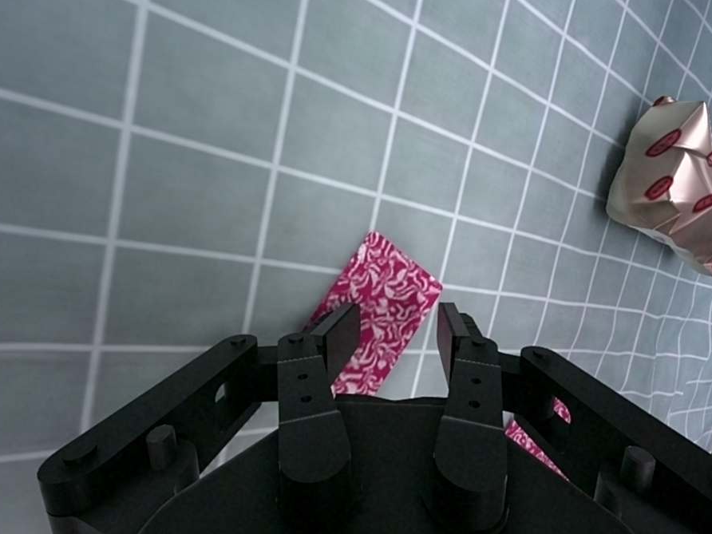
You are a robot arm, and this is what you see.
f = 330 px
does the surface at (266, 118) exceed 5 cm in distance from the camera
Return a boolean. True
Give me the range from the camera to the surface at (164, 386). 9.2 cm.
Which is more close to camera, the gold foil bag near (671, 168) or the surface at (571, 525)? The surface at (571, 525).
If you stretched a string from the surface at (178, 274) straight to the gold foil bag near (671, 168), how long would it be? 27.3 cm.
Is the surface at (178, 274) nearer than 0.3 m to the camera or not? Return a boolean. True
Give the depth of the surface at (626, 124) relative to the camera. 21.0 cm.
